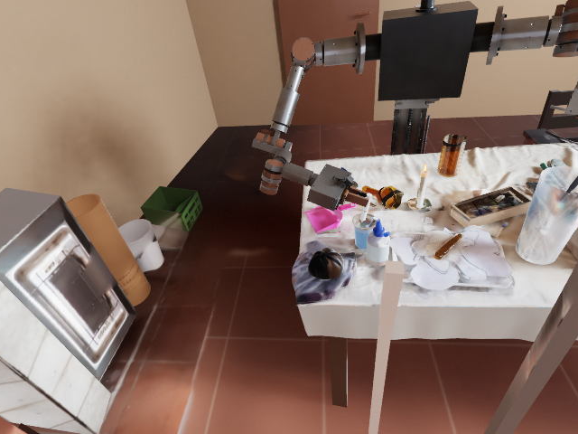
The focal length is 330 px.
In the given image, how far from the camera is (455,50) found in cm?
114.2

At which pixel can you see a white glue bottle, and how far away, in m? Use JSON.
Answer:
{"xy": [377, 256], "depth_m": 0.954}

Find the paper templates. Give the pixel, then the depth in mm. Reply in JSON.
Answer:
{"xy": [479, 258], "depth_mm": 944}

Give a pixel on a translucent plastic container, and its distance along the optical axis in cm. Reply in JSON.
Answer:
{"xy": [537, 244], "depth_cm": 89.5}

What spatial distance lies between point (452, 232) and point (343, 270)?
36.4 centimetres

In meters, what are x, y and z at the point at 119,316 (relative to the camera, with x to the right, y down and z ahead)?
(-0.893, 0.527, 1.675)

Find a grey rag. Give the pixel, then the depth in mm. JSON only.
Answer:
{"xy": [306, 282], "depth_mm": 941}

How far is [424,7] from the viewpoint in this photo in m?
1.14

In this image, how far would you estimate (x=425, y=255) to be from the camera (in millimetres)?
970

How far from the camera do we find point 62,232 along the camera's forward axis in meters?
1.32

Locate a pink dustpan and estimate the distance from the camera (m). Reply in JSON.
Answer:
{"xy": [330, 221], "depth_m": 1.163}

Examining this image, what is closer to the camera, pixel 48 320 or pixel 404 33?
pixel 404 33

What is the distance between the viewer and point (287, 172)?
3.170 ft

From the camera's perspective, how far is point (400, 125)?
5.362 ft

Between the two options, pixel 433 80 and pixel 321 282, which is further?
pixel 433 80

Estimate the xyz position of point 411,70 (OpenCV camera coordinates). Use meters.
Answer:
(0.439, -0.525, 1.211)

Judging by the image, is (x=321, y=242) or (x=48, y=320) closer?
(x=321, y=242)

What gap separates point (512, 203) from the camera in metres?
1.10

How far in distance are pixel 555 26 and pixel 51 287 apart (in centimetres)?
199.1

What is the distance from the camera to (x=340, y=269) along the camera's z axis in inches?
36.50

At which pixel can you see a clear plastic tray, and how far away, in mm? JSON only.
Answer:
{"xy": [495, 283], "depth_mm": 894}

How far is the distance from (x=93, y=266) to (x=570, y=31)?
6.527 ft

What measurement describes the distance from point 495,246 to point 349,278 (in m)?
0.43
